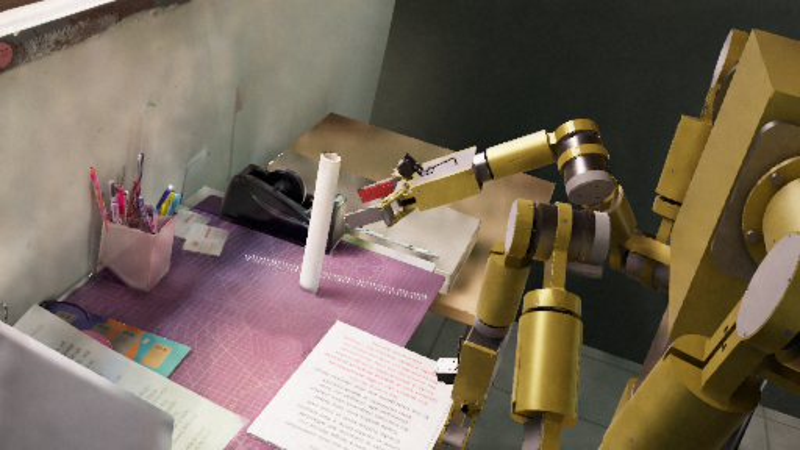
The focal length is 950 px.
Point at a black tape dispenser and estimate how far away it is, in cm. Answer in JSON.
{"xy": [280, 196], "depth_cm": 159.6}
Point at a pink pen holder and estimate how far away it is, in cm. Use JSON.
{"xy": [130, 258], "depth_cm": 135.6}
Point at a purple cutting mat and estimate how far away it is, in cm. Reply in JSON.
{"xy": [260, 316], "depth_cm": 139.3}
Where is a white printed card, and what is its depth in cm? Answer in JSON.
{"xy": [191, 217], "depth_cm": 160.2}
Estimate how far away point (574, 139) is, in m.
1.293
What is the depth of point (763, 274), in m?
0.747
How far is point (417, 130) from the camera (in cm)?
284.6
